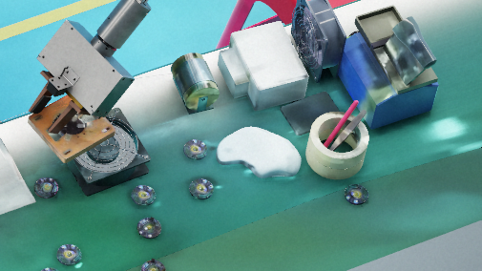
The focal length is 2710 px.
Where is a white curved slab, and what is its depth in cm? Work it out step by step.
Location: (258, 152)
Edges: (222, 140), (299, 166)
Span in pixels = √((299 - 222)² + (166 - 140)²) = 81 px
True span ≈ 13.8 cm
Depth = focal length · true span / span in pixels = 2710 · 13.8 / 81 = 461.7 cm
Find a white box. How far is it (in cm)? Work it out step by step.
Location: (277, 69)
Edges: (251, 27), (272, 106)
Span in pixels = √((272 - 251)² + (106 - 27)²) = 82 px
True span ≈ 14.2 cm
Depth = focal length · true span / span in pixels = 2710 · 14.2 / 82 = 469.3 cm
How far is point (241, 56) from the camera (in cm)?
461.8
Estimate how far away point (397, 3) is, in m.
4.793
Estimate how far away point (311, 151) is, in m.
4.541
